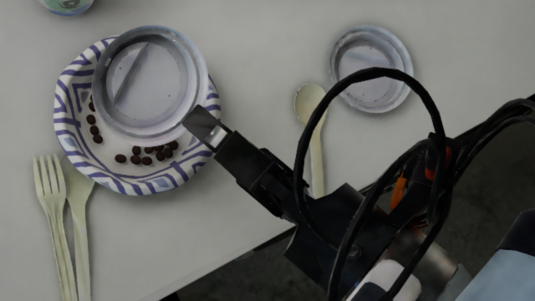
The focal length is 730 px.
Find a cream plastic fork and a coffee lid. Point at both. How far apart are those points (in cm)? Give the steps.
Cream plastic fork: pixel (69, 292), depth ≈ 65.1 cm
Coffee lid: pixel (157, 106), depth ≈ 58.1 cm
Gap in the image plane ≈ 18.3 cm
Depth gap = 65.1 − 58.1 = 7.0 cm
Straight-line distance = √(gap in the image plane² + depth gap²) = √(18.3² + 7.0²) = 19.6 cm
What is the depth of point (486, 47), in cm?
82.1
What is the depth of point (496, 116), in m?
0.589
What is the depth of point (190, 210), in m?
0.697
